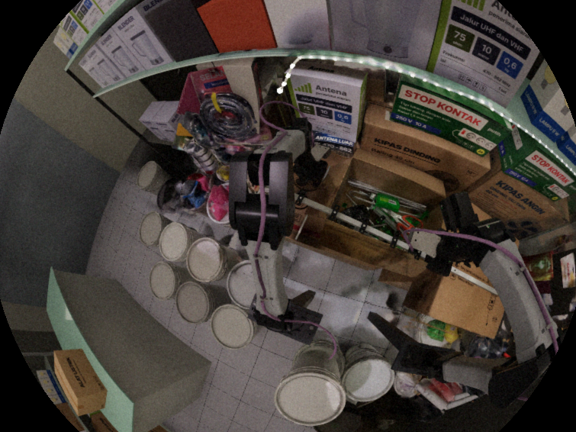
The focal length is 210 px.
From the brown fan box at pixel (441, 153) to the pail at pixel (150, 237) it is 189 centimetres.
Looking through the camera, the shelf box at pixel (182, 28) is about 35 centimetres away.
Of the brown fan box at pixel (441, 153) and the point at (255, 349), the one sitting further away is the point at (255, 349).
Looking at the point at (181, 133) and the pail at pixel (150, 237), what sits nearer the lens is the point at (181, 133).
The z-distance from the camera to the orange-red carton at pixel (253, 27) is 33 centimetres.
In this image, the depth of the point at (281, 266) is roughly 38 centimetres.
